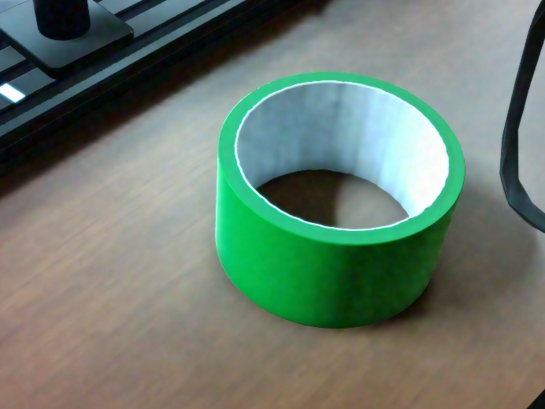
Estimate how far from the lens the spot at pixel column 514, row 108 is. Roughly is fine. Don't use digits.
Nine inches.

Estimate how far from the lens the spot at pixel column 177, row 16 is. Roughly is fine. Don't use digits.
Sixteen inches.

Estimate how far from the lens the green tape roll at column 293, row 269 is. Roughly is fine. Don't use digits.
Eleven inches.

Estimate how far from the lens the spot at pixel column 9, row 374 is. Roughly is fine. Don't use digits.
Eleven inches.

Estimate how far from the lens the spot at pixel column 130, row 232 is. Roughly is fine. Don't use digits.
Thirteen inches.

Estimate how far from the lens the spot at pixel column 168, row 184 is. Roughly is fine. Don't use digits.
Fourteen inches.

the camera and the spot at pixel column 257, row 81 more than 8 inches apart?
Yep.

